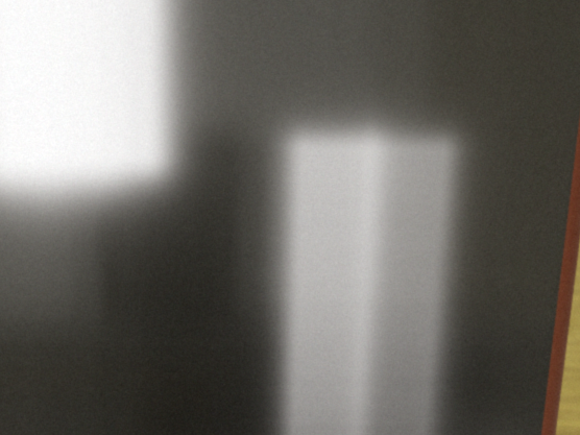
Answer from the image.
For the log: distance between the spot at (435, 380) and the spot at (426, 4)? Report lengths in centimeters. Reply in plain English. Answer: A string stretched from the spot at (435, 380) to the spot at (426, 4) would measure 3.1 cm.
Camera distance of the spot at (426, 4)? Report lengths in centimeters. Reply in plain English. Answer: The distance between the lens and the spot at (426, 4) is 9.5 cm.
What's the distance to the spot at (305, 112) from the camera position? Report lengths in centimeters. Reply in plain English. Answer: The distance from the camera to the spot at (305, 112) is 9.6 cm.
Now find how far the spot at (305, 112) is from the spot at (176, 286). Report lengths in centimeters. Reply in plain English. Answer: The estimated distance from the spot at (305, 112) to the spot at (176, 286) is 1.8 cm.
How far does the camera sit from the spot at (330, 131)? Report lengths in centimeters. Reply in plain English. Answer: The spot at (330, 131) lies at roughly 9.7 cm from the camera.
